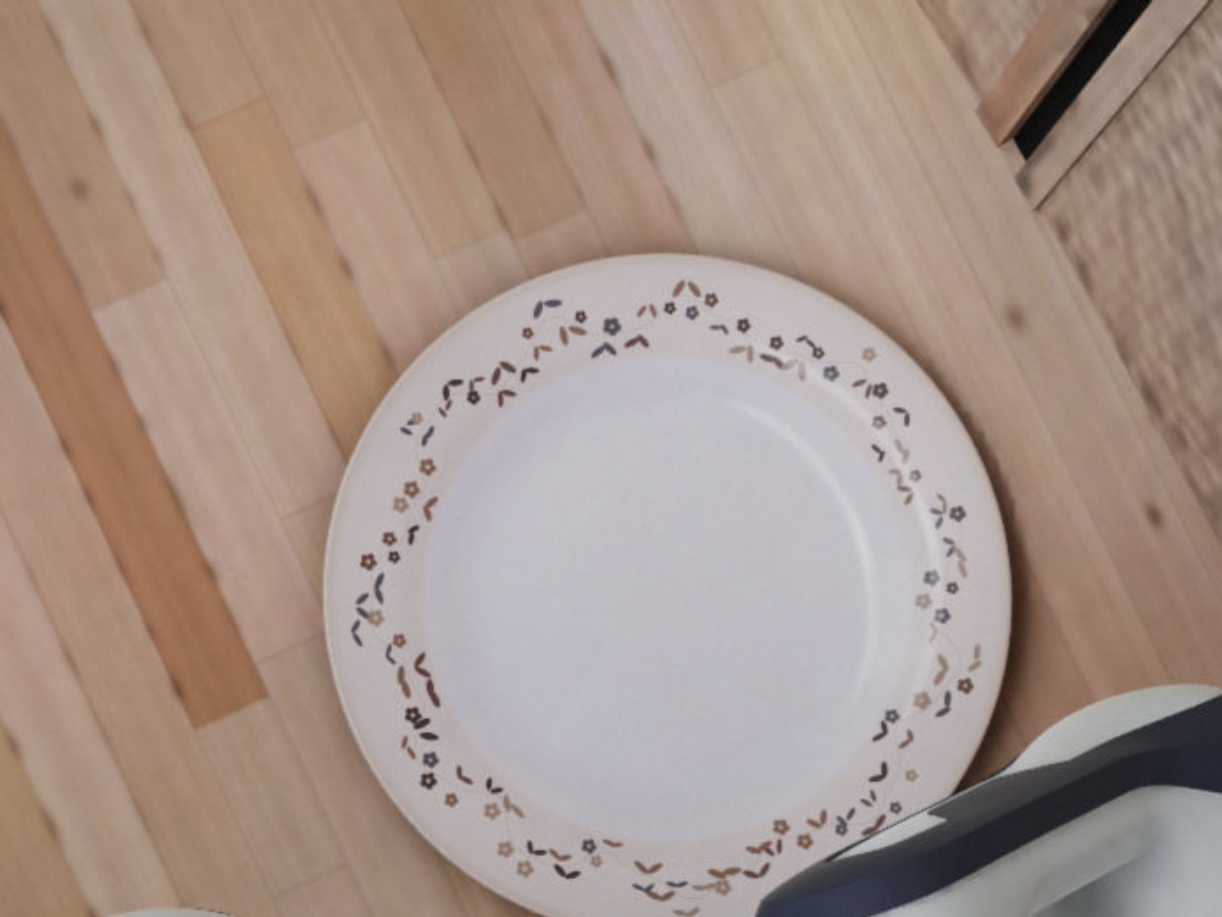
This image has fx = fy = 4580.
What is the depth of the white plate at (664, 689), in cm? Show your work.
Real span ≈ 27.1 cm
Edge pixels: (377, 779), (944, 395)
Apparent span = √((944 - 377)² + (779 - 395)²) = 685 px
Depth = focal length × real span / apparent span = 4580 × 27.1 / 685 = 181.2 cm
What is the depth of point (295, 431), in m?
1.811
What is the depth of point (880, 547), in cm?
181.7
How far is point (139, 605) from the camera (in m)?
1.795
